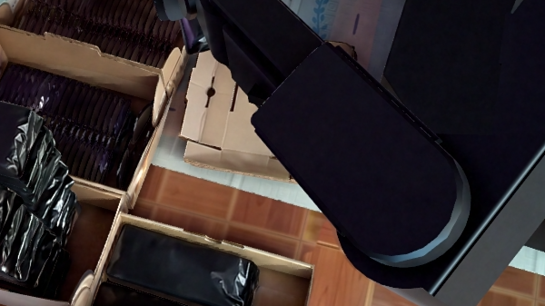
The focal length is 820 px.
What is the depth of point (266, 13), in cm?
65.3
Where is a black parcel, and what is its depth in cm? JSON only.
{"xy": [231, 299], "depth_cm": 100.9}
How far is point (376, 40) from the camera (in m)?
1.22
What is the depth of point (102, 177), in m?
1.13
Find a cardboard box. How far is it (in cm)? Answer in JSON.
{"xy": [14, 13], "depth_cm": 121.2}
